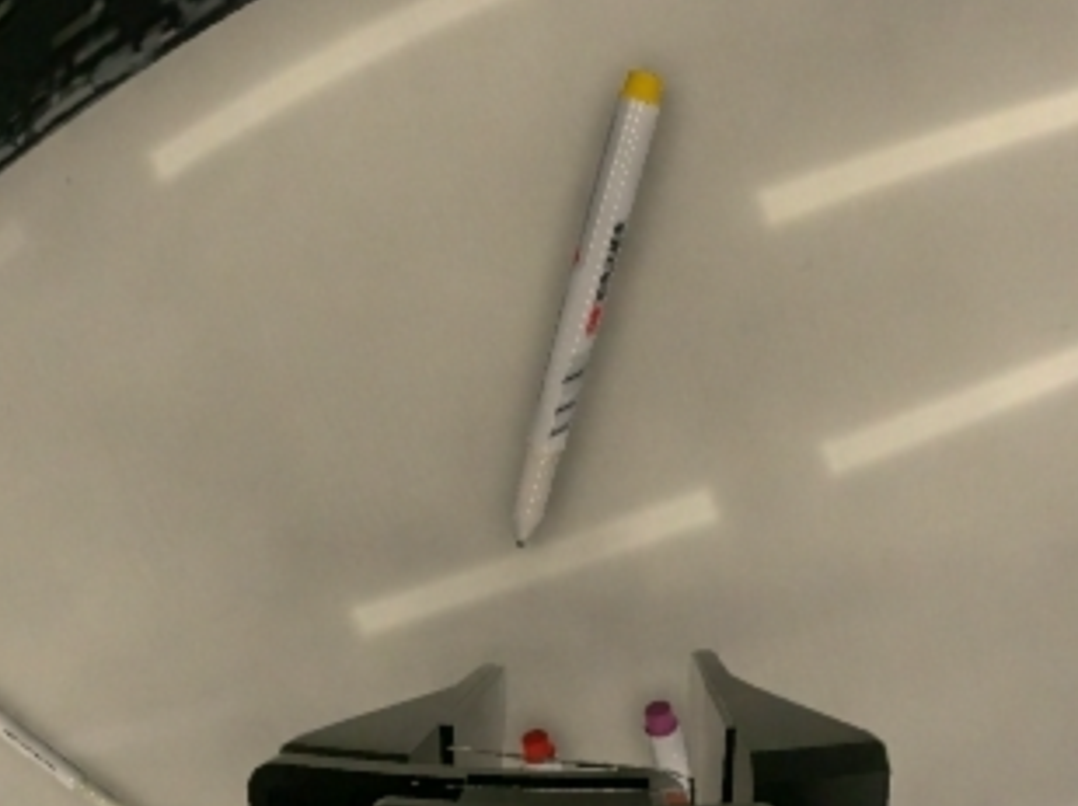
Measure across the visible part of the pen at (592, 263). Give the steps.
Real size ≈ 12.7 cm
Endpoints: (515, 537), (646, 73)
Size in pixels = √((646 - 515)² + (537 - 73)²) = 482 px
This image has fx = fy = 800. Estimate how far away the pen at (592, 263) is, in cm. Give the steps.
Distance from the camera = focal length · real size / size in pixels = 800 · 12.7 / 482 = 21.1 cm
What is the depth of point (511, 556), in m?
0.23
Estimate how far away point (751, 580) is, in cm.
23.0
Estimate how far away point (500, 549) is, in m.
0.23
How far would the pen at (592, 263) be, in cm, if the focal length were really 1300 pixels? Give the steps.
Distance from the camera = focal length · real size / size in pixels = 1300 · 12.7 / 482 = 34.3 cm
